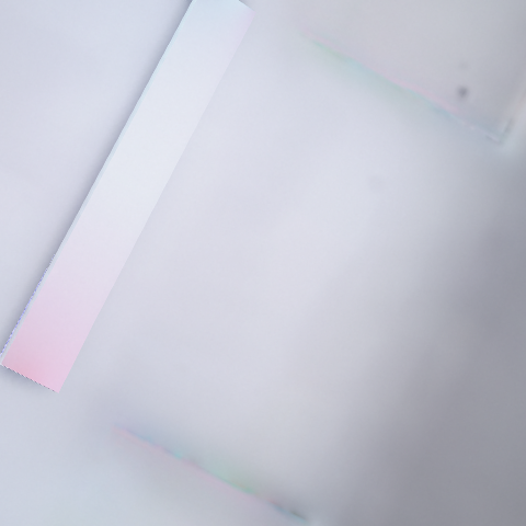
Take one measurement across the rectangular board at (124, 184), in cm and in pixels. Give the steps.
Real size ≈ 3.9 cm
Edges: (99, 172), (156, 201)
Size in the image = √((156 - 99)² + (201 - 172)²) = 64 px
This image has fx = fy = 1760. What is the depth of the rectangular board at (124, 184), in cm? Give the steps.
Depth = focal length × real size / size in the image = 1760 × 3.9 / 64 = 107.2 cm
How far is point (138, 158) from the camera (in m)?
1.012
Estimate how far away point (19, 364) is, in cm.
99.8
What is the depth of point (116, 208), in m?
1.010
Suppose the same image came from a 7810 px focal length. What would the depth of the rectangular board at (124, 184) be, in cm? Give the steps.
Depth = focal length × real size / size in the image = 7810 × 3.9 / 64 = 475.9 cm
